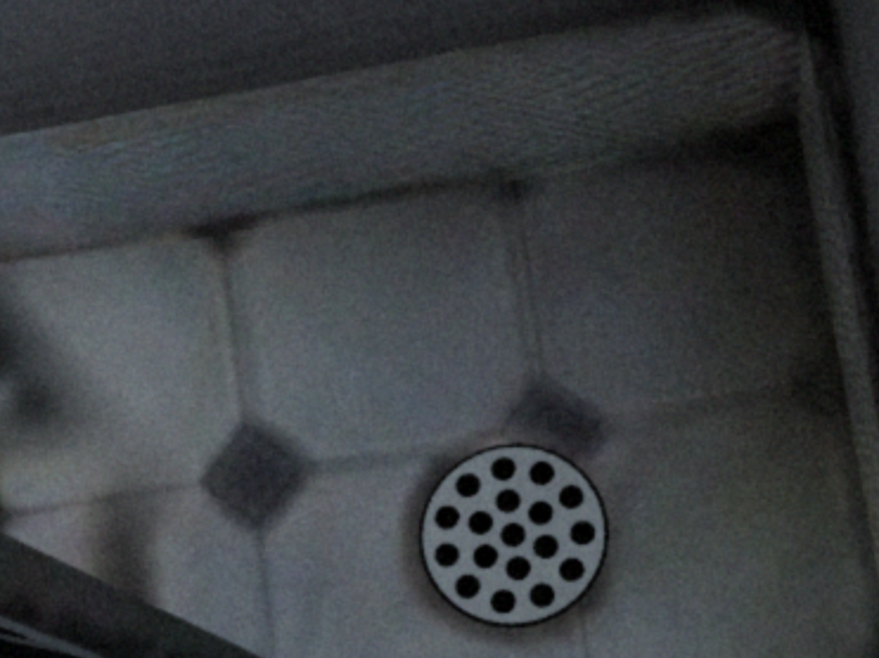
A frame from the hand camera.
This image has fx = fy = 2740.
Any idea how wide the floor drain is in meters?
0.08 meters

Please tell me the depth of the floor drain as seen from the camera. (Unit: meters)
1.20 meters

